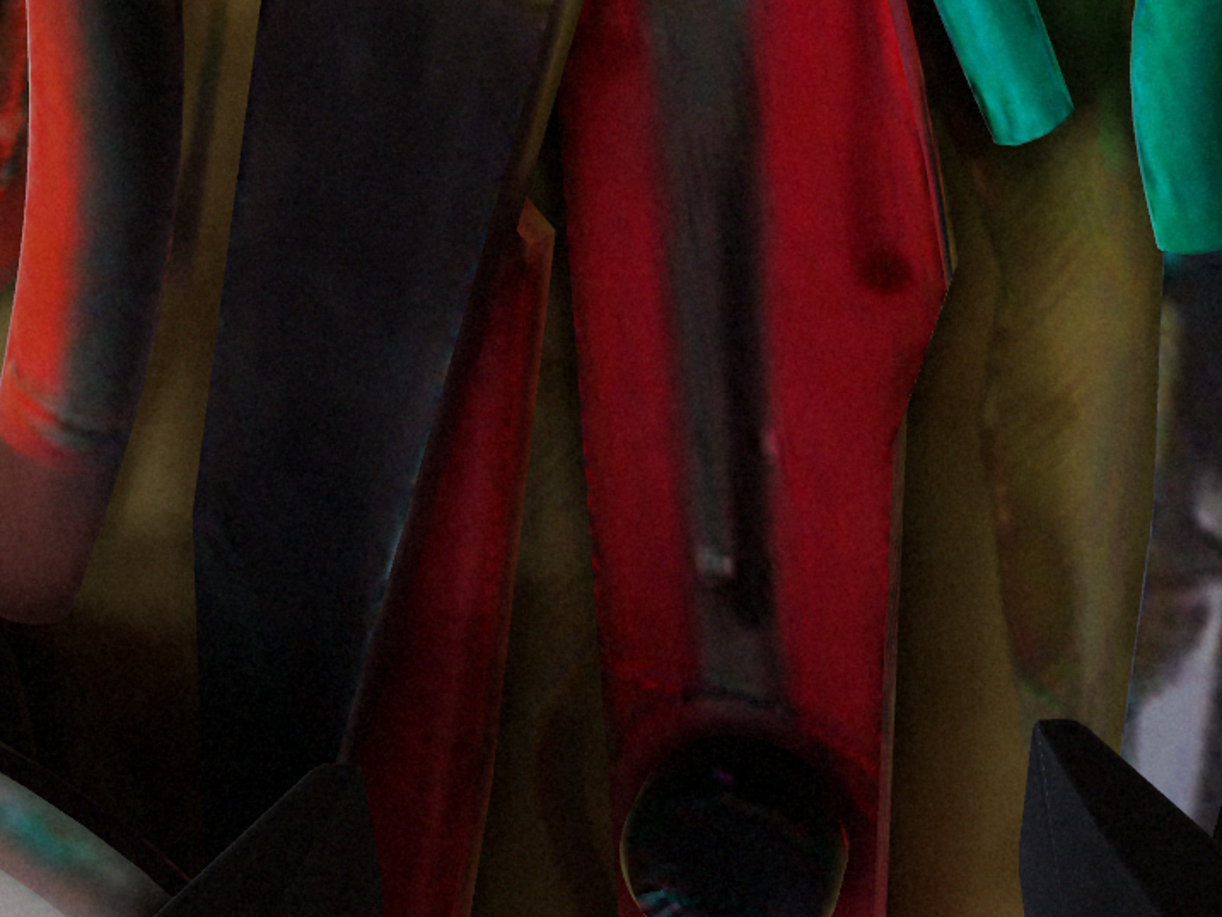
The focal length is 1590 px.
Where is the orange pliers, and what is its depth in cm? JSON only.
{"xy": [81, 94], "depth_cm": 14.2}
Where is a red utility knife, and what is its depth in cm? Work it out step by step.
Position in the image: (744, 870)
Edge pixels: (588, 508), (904, 484)
Size in the image = sqrt((904 - 588)^2 + (508 - 484)^2) = 317 px
Real size: about 3.3 cm
Distance from the camera = focal length * real size / size in the image = 1590 * 3.3 / 317 = 16.6 cm
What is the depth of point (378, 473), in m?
0.16
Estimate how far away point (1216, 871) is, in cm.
8.3
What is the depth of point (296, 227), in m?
0.15
